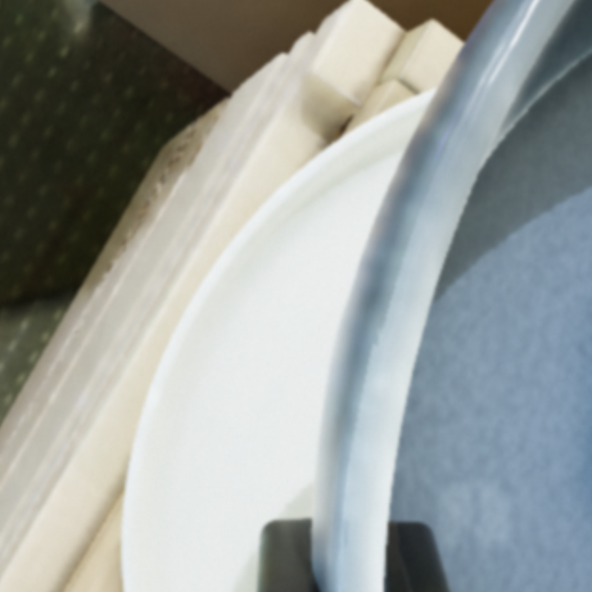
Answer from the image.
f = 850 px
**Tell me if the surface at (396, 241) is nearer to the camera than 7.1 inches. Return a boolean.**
true

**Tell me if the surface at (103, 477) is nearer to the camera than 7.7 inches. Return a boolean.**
false

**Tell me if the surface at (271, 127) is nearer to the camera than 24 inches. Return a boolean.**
true

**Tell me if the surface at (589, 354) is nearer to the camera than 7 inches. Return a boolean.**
true

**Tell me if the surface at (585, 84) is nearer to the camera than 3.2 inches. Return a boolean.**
false

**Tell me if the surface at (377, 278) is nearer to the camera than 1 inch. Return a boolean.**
false

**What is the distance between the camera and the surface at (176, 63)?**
37.3 inches

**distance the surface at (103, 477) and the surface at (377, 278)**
8.5 inches

